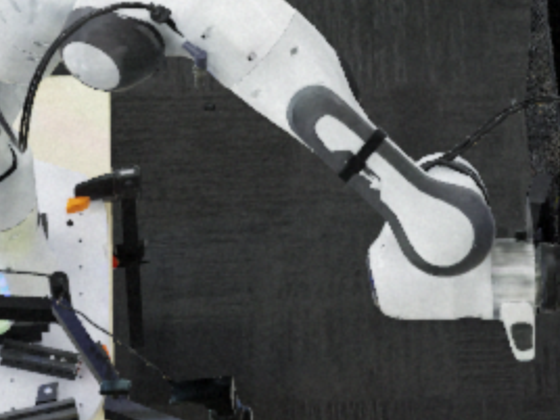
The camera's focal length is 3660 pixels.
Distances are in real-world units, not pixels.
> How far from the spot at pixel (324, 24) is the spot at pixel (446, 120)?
about 28 cm
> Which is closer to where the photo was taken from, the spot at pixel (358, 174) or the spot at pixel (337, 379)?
the spot at pixel (358, 174)
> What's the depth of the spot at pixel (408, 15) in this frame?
about 580 cm
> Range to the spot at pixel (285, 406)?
about 532 cm
